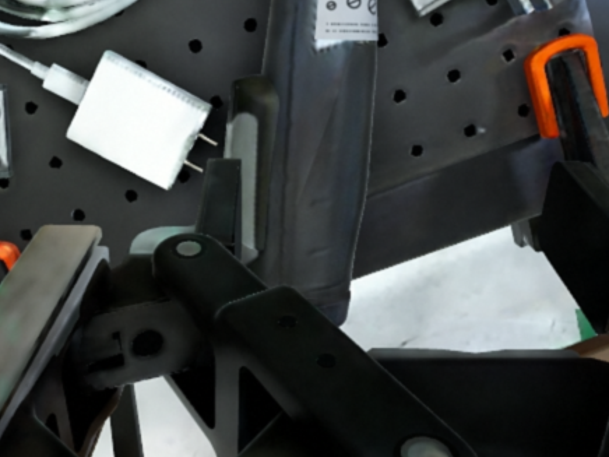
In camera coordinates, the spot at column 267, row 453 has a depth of 3.3 inches.
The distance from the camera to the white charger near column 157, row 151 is 11.6 inches.
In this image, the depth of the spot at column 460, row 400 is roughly 3.6 inches.
